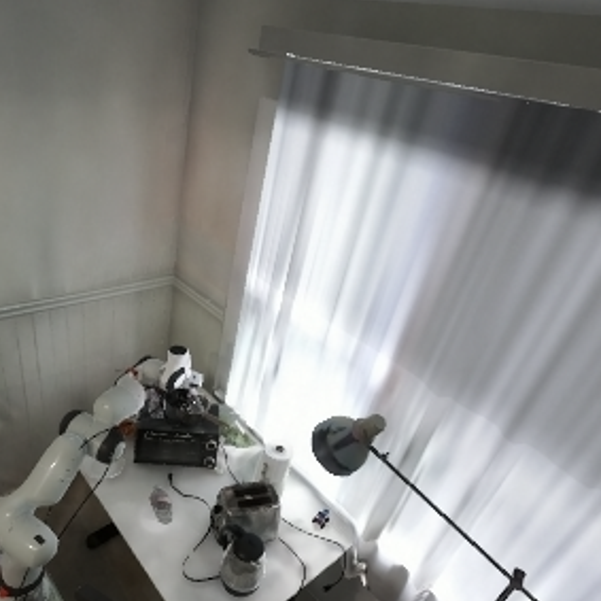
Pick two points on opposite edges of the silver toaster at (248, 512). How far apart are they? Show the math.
Real size ≈ 27.8 cm
Endpoints: (210, 514), (280, 511)
Size in the image = √((280 - 210)² + (514 - 511)²) = 70 px
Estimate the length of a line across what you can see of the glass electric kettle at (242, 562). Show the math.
Real size ≈ 22.7 cm
Endpoints: (242, 529), (242, 596)
Size in the image = 596 - 529 = 67 px
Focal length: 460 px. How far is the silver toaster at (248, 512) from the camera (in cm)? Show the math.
Distance from the camera = focal length · real size / size in the image = 460 · 27.8 / 70 = 182.7 cm
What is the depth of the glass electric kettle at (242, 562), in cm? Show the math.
Distance from the camera = focal length · real size / size in the image = 460 · 22.7 / 67 = 155.9 cm
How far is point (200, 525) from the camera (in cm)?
182.8
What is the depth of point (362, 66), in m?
1.47
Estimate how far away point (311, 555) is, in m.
1.80
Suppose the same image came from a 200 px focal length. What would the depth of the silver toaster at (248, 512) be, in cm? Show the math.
Distance from the camera = focal length · real size / size in the image = 200 · 27.8 / 70 = 79.4 cm
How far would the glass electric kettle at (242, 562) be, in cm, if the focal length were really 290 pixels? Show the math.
Distance from the camera = focal length · real size / size in the image = 290 · 22.7 / 67 = 98.3 cm
